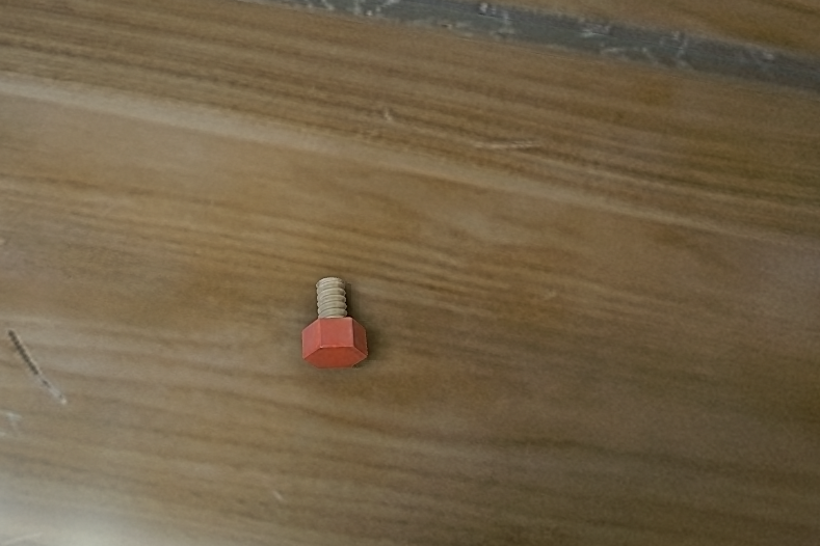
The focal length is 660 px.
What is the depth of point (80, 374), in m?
0.259
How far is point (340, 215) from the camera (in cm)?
28.7
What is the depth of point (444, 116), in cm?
30.7
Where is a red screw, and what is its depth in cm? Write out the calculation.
Position in the image: (320, 350)
Edge pixels: (335, 277), (335, 368)
Size in the image = 368 - 277 = 91 px
Actual size ~ 3.6 cm
Depth = focal length * actual size / size in the image = 660 * 3.6 / 91 = 26.1 cm
